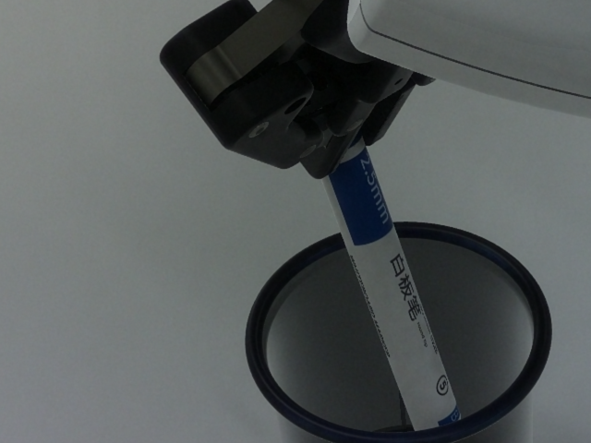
depth at the surface at <340, 89> = 14.9 inches
camera depth of the surface at <537, 315> = 17.4 inches
true distance the surface at <260, 442> to the surface at <584, 274> = 5.8 inches
nearer of the surface at <408, 348> and the surface at <260, 442> = The surface at <408, 348>
the surface at <408, 348> to the surface at <340, 89> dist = 4.2 inches
distance from camera to the surface at <193, 284> = 24.0 inches
the surface at <584, 274> vs the surface at <371, 171> nearer camera = The surface at <371, 171>
